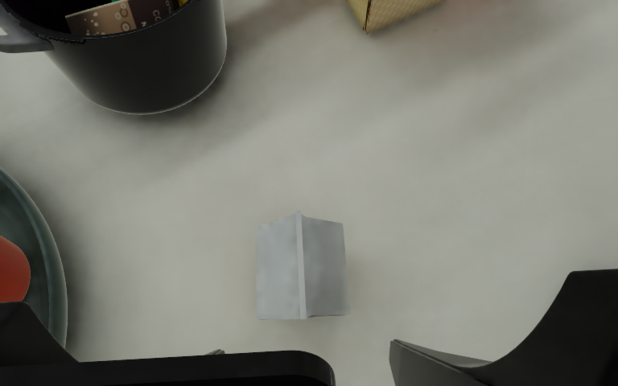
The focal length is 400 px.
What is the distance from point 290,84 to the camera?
0.287 m

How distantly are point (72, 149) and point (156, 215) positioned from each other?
0.077 m

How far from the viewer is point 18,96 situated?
283mm

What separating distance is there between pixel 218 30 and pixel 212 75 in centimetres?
3.0

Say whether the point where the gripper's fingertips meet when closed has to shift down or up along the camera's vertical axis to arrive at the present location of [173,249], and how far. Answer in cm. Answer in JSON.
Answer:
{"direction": "up", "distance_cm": 2.7}

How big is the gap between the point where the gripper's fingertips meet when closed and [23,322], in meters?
0.120

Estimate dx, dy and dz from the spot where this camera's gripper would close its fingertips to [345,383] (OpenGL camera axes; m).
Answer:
(0.022, -0.047, -0.075)

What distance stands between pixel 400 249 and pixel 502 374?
181mm

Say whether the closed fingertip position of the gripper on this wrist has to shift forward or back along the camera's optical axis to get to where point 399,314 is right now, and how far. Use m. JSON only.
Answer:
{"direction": "forward", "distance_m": 0.086}

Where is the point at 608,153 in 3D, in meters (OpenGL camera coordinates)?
(0.204, 0.027, -0.273)

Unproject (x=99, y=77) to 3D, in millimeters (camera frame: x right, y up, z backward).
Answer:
(-115, 63, -220)

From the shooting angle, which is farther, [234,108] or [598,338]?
[234,108]

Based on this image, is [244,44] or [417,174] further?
[244,44]

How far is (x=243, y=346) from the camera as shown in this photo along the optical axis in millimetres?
237

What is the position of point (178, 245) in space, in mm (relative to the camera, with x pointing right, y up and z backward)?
(-83, -33, -254)

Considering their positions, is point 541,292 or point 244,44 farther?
point 244,44

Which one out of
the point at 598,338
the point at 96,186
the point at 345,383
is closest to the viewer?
the point at 598,338

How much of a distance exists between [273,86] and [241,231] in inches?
4.18

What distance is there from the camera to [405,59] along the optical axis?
293 millimetres

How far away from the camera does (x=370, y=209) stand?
0.261 meters

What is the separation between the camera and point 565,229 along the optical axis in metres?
0.258

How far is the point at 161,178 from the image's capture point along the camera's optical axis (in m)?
0.266

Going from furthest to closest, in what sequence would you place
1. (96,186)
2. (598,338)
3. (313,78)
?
(313,78) → (96,186) → (598,338)

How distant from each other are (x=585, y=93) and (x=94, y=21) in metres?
0.332

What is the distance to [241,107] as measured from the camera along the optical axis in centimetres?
28.1

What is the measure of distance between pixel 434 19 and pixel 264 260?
0.777 ft

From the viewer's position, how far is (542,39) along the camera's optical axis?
298 millimetres
